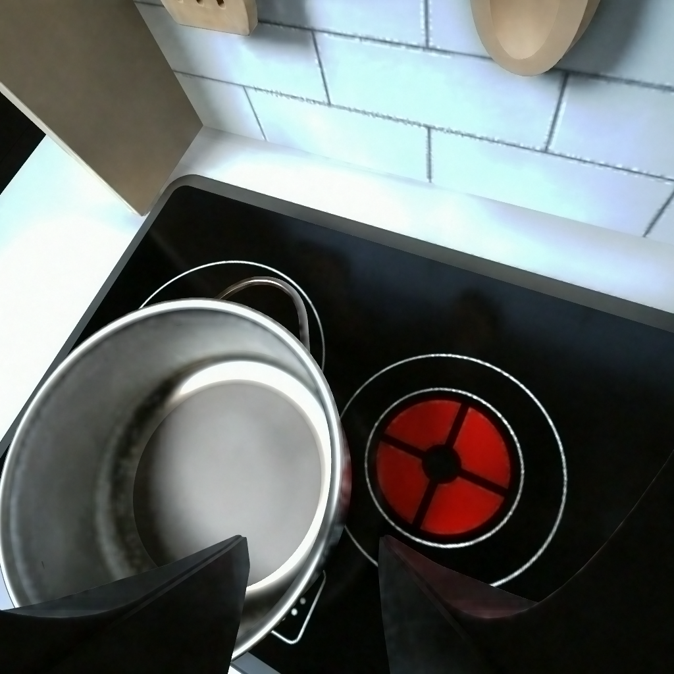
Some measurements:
Measured from the camera, the point at (241,270) is 24cm away.
In the depth comparison of the point at (638,227) and the point at (222,610), the closer one is the point at (222,610).
The camera is separated from the point at (411,141) by 23cm.
A string stretched from the point at (411,141) to the point at (141,424) would measure 18cm.
The point at (638,227) lies at a distance from the point at (222,610) of about 21cm.
Seen from the camera, the point at (669,18) lies at a depth of 14cm.
From the lens, the point at (141,424) is about 22cm away.
